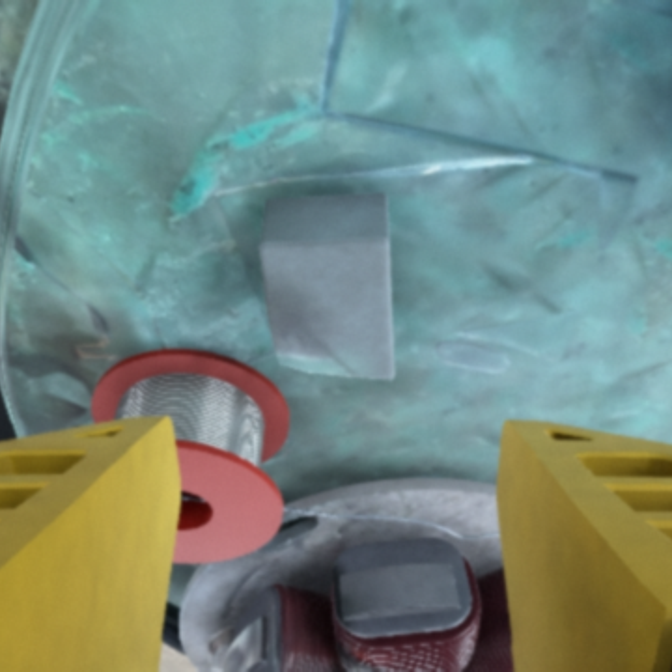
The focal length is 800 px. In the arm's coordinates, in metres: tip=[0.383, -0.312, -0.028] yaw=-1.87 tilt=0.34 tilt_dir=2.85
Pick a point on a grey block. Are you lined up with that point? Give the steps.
Grey block: pixel (348, 282)
Going straight down, the gripper lands at: (341, 280)
Gap right in the picture: about 0.001 m
Gap up in the picture: about -0.001 m
Picture right, in the arm's axes = (cos(yaw), sin(yaw)) = (cos(-1.87), sin(-1.87)) = (-0.295, -0.956)
Picture up, in the arm's axes = (-sin(yaw), cos(yaw)) = (0.956, -0.295)
Move = gap right * picture right + gap up * picture up = 0.001 * (-0.295, -0.956) + (-0.001) * (0.956, -0.295) = (-0.001, -0.001) m
Target = tip + move = (0.383, -0.312) + (-0.001, -0.001) = (0.382, -0.313) m
Distance to move = sqrt((-0.001)^2 + (-0.001)^2) = 0.001 m
Lined up (within 0.02 m)? 0.001 < 0.02, so yes
